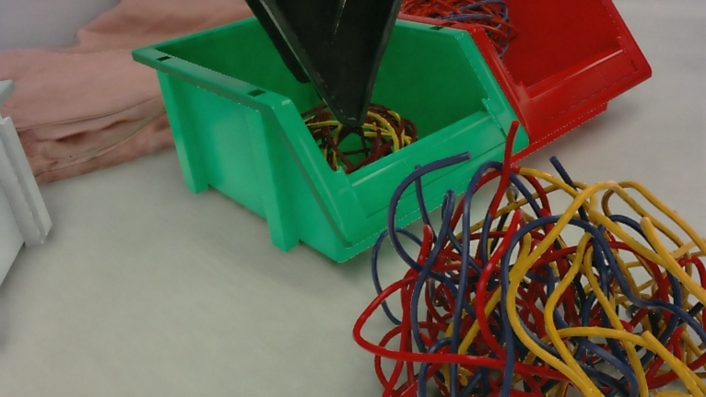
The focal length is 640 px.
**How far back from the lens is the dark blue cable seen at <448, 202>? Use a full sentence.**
The picture puts the dark blue cable seen at <448, 202> at a depth of 192 mm.

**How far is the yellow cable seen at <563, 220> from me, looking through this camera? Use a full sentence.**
Judging by eye, the yellow cable seen at <563, 220> is 157 mm from the camera.

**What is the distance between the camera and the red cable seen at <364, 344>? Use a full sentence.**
Relative to the camera, the red cable seen at <364, 344> sits at a depth of 173 mm.

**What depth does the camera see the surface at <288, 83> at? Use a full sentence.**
In this image, the depth of the surface at <288, 83> is roughly 420 mm.

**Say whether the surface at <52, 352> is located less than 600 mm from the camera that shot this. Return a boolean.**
true

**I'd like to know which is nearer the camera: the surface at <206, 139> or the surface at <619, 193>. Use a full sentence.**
For the surface at <206, 139> versus the surface at <619, 193>, closer to the camera is the surface at <619, 193>.

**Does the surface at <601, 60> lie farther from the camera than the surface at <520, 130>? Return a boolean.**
true

